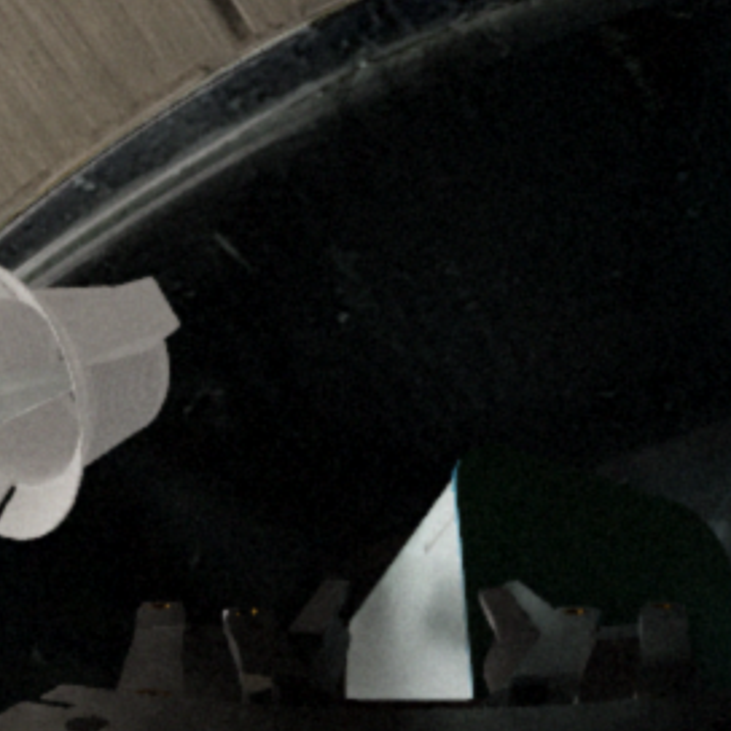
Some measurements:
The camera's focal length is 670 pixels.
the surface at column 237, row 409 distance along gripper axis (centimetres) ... 11.7
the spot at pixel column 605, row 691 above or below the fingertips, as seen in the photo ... below
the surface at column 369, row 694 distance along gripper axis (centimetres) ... 3.7
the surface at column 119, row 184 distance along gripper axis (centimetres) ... 5.3
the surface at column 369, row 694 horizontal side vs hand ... left
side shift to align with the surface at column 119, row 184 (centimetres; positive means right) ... -12.5
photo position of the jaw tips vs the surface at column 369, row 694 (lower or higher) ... higher
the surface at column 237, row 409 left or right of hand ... left
